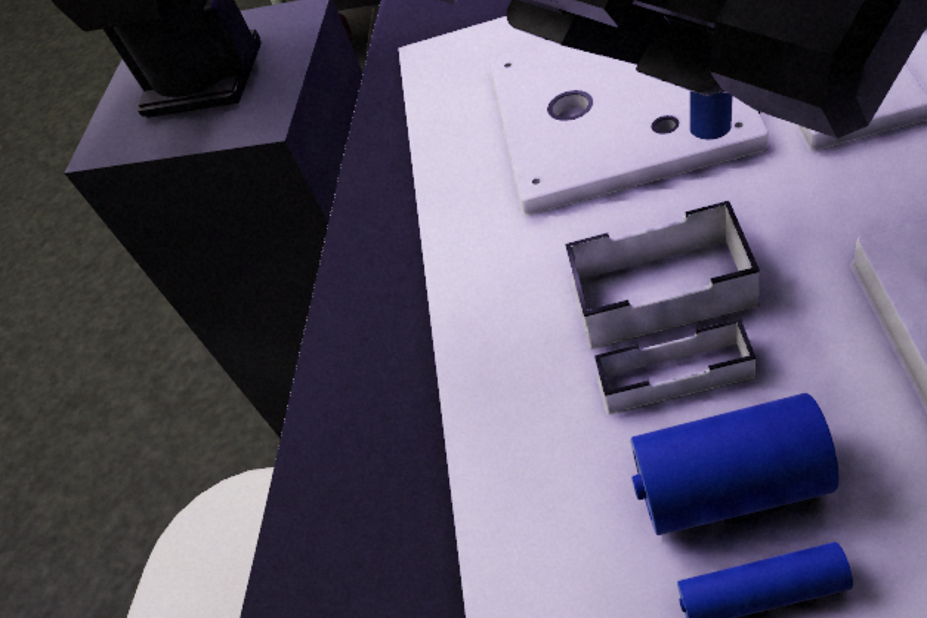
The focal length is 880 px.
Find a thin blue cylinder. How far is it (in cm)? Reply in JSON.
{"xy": [828, 568], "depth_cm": 25.9}
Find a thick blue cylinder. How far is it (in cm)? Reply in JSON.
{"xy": [682, 490], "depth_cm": 26.8}
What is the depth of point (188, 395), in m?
1.585
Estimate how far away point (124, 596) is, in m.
1.374
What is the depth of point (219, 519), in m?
1.043
